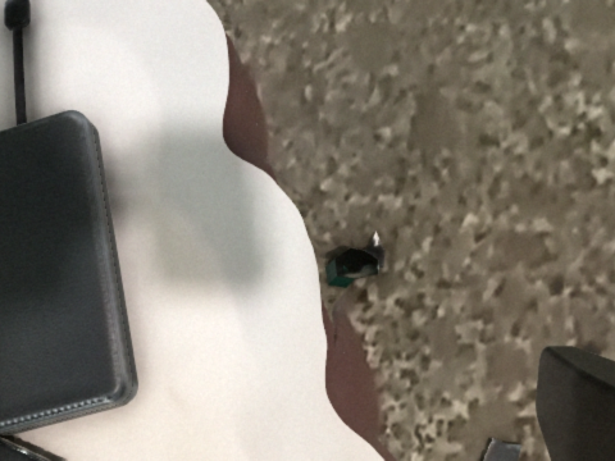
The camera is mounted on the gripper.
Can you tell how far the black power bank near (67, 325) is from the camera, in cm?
about 34.5 centimeters
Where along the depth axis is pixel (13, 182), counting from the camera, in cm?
about 37.1 centimeters
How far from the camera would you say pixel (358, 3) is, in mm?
about 395 millimeters
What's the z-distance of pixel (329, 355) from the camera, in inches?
about 13.6 inches
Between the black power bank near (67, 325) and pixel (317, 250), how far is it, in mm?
about 113 millimeters
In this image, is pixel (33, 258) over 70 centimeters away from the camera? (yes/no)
no
